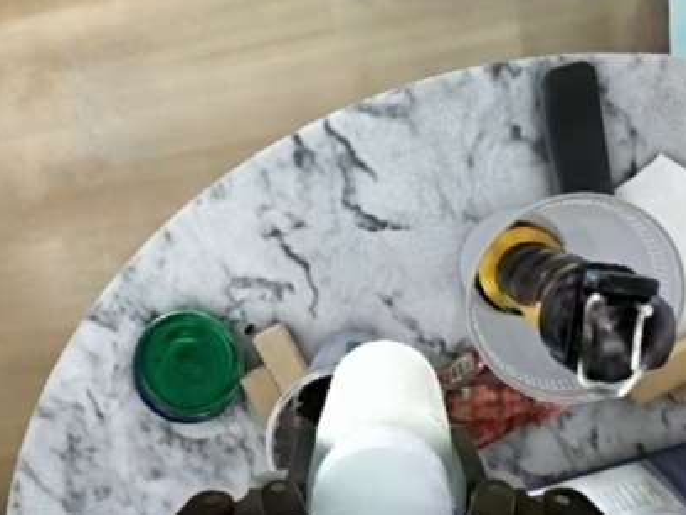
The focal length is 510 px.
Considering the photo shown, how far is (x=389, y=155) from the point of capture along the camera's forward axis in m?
0.40

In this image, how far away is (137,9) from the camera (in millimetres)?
1119

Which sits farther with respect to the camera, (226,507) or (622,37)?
(622,37)

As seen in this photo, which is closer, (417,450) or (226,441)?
(417,450)

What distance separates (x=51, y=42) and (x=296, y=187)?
1.01m

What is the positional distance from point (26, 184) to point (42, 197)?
0.147 feet

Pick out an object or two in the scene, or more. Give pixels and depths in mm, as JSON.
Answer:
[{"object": "black rounded block", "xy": [587, 153], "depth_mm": 371}, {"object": "green lid", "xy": [168, 359], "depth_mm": 427}]

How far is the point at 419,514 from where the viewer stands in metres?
0.16

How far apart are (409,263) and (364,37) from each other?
2.711 ft

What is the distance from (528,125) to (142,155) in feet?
3.20

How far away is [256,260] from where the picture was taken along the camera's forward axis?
418 millimetres

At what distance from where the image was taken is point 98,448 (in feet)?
1.49

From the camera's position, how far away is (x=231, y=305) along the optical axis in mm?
426

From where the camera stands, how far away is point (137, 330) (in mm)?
434

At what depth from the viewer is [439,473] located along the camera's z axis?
0.524 ft

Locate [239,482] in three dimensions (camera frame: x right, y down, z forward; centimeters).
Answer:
(-9.0, 19.9, 45.0)

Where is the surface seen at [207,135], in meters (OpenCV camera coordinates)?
(-0.291, -0.262, 1.149)

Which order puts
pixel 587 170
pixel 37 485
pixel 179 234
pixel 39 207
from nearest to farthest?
pixel 587 170 → pixel 179 234 → pixel 37 485 → pixel 39 207
